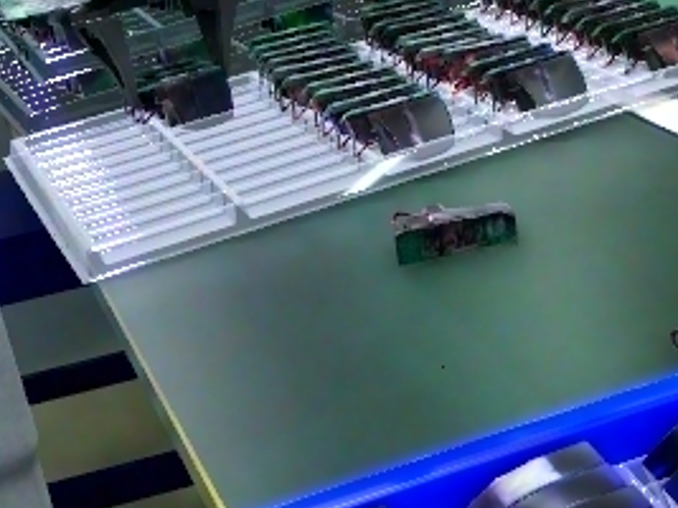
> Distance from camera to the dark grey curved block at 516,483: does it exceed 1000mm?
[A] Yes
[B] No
[B]
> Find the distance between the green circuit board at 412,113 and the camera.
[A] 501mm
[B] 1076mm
[B]
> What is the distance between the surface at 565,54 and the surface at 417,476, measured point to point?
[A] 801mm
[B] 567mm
[B]
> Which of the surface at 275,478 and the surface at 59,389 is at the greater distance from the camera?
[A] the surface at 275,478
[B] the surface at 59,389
[B]
